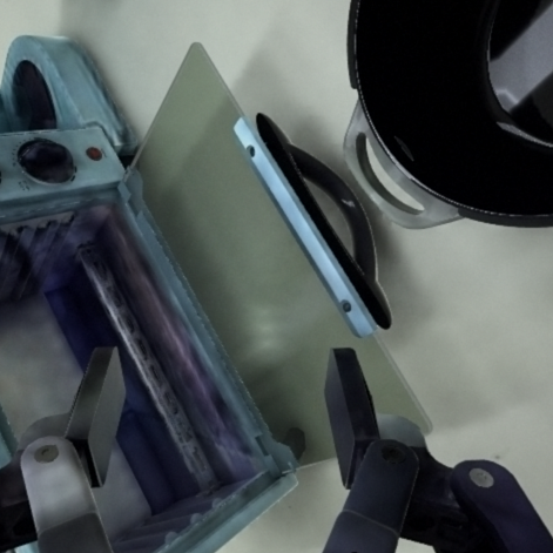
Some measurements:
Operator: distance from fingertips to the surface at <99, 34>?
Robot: 0.368 m.
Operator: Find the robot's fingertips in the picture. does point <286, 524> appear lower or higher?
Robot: Lower.
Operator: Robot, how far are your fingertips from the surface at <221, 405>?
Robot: 0.227 m.
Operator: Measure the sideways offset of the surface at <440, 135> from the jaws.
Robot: 0.084 m right.
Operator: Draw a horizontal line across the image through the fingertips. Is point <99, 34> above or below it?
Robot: Above.
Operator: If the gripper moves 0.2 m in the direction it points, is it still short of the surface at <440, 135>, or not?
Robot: No.
